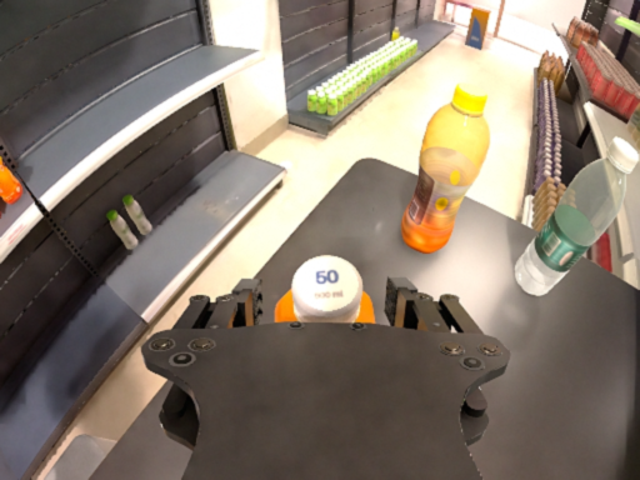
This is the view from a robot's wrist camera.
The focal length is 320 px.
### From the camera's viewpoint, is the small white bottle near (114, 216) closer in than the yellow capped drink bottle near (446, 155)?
No.

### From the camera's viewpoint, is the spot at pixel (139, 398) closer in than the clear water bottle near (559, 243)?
No.

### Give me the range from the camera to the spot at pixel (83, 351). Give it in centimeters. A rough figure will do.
91 centimeters.

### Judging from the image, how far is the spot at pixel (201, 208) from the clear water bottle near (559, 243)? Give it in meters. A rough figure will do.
1.28 meters.

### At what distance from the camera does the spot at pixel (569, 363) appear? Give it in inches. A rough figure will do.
12 inches.

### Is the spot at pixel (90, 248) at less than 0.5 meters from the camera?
No.

